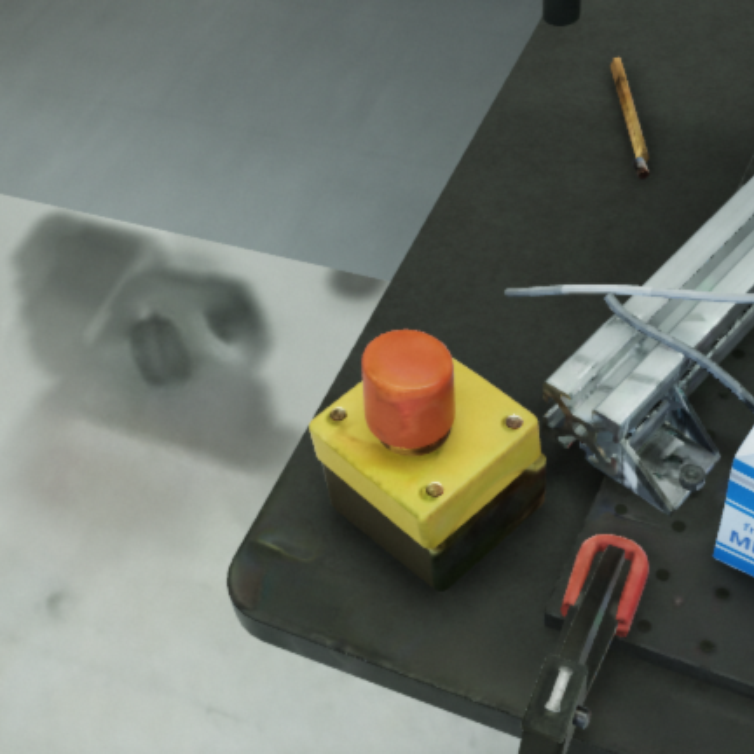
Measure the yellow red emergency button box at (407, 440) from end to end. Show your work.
Physical size ≈ 9.8 cm
Endpoints: (347, 392), (516, 527)
Apparent size = √((516 - 347)² + (527 - 392)²) = 216 px
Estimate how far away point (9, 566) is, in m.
1.450
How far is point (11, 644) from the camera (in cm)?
138.7
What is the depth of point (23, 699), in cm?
134.5
